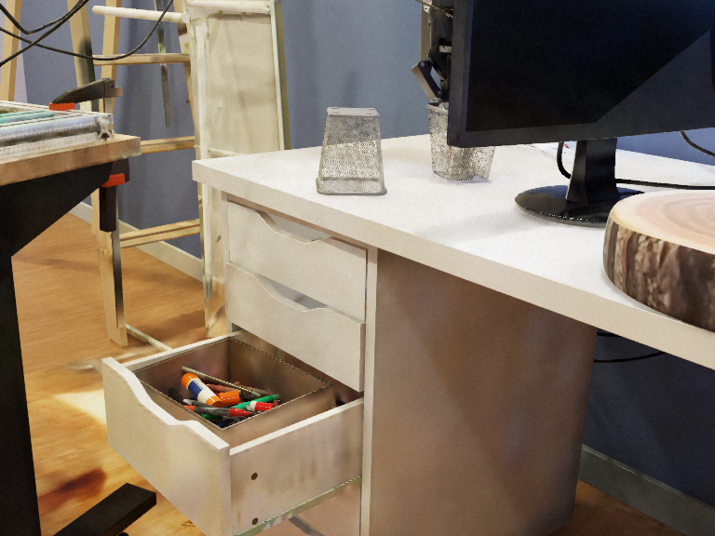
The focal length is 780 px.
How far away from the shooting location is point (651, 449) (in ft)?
5.229

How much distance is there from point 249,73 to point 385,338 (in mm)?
1155

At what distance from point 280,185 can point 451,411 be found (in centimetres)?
43.0

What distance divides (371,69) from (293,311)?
1028 millimetres

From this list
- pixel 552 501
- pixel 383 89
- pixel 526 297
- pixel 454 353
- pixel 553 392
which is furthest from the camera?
pixel 383 89

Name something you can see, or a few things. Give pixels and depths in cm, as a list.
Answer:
- gray mesh pen holder (440, 175): 117.8 cm
- closed drawer (330, 344): 109.5 cm
- black cable (638, 182): 110.2 cm

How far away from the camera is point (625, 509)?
163.1 centimetres

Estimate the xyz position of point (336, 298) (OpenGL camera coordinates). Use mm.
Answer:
(-29, -42, -1074)

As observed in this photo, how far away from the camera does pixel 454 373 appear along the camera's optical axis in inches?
46.20

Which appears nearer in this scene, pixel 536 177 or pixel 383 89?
pixel 536 177

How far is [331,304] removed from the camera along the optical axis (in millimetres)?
1085

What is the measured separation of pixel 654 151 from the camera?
4.813 feet

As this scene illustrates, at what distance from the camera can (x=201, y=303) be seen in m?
2.649

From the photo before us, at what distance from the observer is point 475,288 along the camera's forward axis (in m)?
1.152

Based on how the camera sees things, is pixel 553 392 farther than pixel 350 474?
Yes

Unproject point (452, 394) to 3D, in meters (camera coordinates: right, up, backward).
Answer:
(0.145, -0.192, -1.184)

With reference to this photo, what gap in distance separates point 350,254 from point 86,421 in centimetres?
115.0

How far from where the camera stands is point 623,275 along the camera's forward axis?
72.2cm
